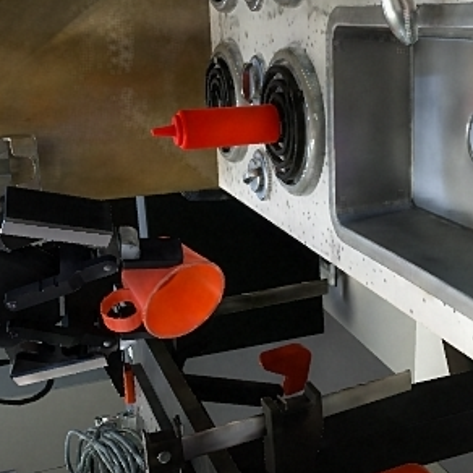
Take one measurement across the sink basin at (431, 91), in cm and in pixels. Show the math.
Real size ≈ 18.5 cm
Opposite edges: (420, 4), (420, 288)
Apparent size = 288 − 4 = 284 px
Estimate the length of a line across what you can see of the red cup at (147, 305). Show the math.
Real size ≈ 7.8 cm
Opposite edges: (105, 324), (223, 272)
Apparent size = √((223 − 105)² + (324 − 272)²) = 129 px
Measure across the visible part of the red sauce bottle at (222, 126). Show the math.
Real size ≈ 11.1 cm
Opposite edges: (152, 132), (280, 122)
Apparent size = √((280 − 152)² + (132 − 122)²) = 128 px
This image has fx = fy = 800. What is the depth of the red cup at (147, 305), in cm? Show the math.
Depth = focal length × real size / apparent size = 800 × 7.8 / 129 = 48.4 cm
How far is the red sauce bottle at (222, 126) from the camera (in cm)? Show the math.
Depth = focal length × real size / apparent size = 800 × 11.1 / 128 = 69.4 cm
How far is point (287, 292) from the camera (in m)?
0.883
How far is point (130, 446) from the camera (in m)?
0.769
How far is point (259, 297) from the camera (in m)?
0.871
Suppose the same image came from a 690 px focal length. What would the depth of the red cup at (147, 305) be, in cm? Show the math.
Depth = focal length × real size / apparent size = 690 × 7.8 / 129 = 41.7 cm
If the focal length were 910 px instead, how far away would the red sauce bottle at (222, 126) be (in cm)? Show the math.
Depth = focal length × real size / apparent size = 910 × 11.1 / 128 = 78.9 cm
